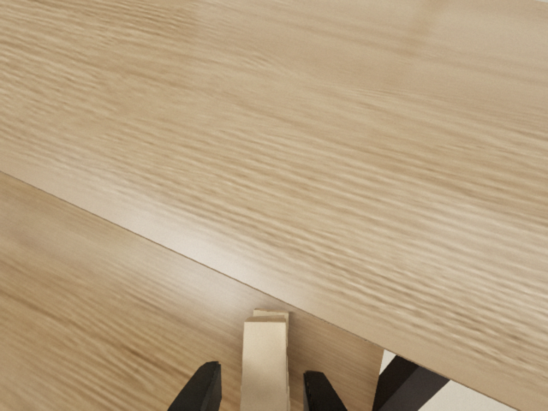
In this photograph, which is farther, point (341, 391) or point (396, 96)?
point (341, 391)

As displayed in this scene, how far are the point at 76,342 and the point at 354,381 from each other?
0.240 meters

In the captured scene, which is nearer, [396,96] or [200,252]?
[200,252]

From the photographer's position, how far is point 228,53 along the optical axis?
0.108m

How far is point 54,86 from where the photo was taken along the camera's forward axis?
0.339 ft

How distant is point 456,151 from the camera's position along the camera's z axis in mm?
84

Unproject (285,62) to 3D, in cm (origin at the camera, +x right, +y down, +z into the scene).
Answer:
(0.6, -7.3, 10.4)

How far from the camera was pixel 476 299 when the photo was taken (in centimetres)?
6.5

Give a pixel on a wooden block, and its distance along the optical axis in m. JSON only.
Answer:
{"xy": [268, 312], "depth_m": 0.171}

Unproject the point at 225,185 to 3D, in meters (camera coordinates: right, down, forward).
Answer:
(-0.019, -0.008, 0.081)

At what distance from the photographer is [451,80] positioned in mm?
97

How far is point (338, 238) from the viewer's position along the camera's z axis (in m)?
0.073

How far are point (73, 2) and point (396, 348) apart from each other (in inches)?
9.60

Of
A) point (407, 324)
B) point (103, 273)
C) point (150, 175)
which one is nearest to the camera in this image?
point (407, 324)

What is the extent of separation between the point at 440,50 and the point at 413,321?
128mm

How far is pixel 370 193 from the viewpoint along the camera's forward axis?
3.09 inches

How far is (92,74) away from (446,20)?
0.191m

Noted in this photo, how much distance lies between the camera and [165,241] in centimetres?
7.4
